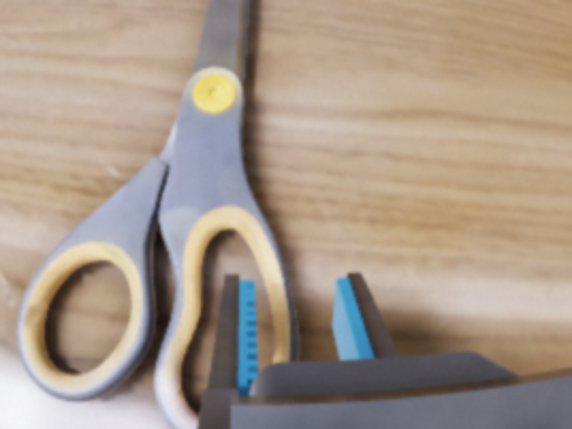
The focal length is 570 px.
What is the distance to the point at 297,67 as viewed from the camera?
0.659ft

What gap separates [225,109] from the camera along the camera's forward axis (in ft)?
0.59

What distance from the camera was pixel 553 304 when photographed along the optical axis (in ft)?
0.60

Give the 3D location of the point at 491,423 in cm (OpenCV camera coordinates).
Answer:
(1.4, 1.5, 3.7)

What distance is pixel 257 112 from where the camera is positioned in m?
0.20

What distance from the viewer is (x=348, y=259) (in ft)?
0.60

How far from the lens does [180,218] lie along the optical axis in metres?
0.17

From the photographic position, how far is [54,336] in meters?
0.17

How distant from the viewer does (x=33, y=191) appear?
180mm

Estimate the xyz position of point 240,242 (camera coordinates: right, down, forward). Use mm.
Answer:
(-14, 9, 181)

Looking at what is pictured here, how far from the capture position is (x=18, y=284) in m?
0.17

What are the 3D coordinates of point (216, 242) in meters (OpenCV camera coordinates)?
(-0.022, 0.009, 0.181)
